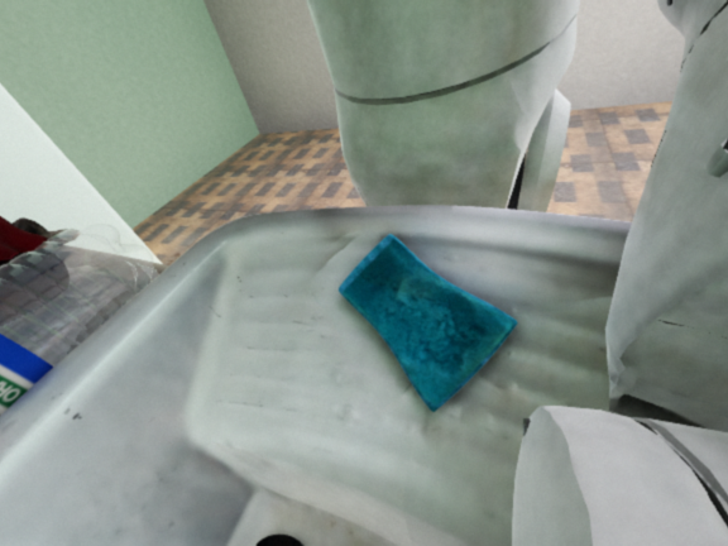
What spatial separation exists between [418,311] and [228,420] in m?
0.19

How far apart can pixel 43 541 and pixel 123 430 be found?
6.7 cm

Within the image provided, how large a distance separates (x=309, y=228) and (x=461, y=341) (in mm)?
165

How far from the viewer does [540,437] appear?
0.07m

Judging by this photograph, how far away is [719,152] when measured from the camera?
0.222ft

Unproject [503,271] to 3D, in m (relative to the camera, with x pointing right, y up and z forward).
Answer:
(0.100, 0.002, 0.217)

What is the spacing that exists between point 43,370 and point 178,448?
119mm

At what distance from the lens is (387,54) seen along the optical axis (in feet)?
0.73

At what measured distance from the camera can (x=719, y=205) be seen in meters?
0.07

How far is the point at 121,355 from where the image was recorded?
0.716 feet

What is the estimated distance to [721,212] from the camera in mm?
65

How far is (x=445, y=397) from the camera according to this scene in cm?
19.6

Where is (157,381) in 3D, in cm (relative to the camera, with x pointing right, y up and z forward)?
(-16.8, -8.8, 24.2)

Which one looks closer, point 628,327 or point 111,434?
point 628,327

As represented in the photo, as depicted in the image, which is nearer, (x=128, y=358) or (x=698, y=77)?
(x=698, y=77)

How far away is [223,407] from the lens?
265mm

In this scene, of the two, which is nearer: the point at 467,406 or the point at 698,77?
the point at 698,77
